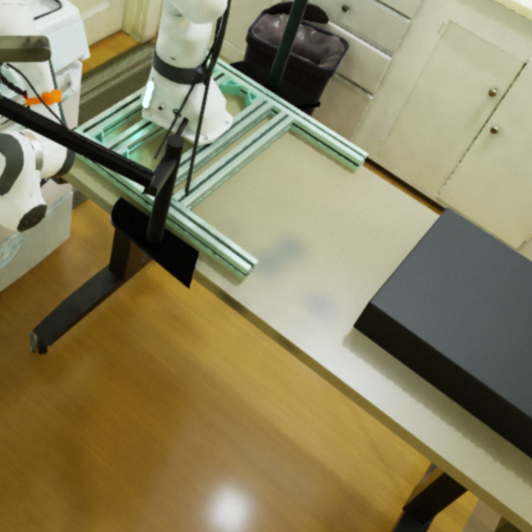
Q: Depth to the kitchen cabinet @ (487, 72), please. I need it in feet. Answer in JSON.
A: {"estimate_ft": 8.0}
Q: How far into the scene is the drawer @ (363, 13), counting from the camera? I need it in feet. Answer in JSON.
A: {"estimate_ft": 8.5}
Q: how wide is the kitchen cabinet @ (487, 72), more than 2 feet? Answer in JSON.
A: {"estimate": false}
